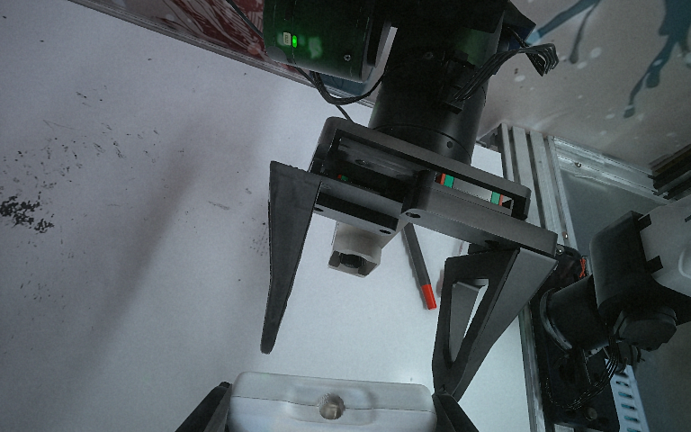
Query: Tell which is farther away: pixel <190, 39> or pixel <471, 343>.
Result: pixel <190, 39>
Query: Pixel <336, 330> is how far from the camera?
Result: approximately 0.347 meters
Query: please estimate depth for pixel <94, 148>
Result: approximately 0.372 meters
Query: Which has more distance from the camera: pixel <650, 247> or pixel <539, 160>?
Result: pixel <539, 160>
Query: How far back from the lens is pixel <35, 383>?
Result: approximately 0.267 meters
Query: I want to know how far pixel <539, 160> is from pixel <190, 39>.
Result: approximately 0.542 meters
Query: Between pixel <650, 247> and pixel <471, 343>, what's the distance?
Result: approximately 0.213 meters
